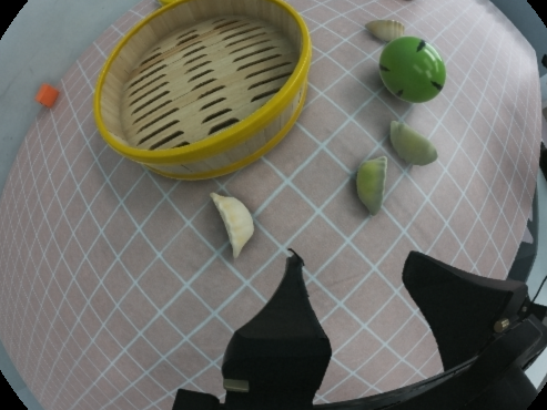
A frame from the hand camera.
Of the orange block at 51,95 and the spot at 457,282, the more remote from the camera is the orange block at 51,95.
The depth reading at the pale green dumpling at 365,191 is 7 inches.
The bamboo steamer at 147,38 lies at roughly 7 inches from the camera.
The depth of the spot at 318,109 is 8 inches.
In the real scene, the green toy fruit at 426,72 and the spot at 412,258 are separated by 7 inches, point to point.
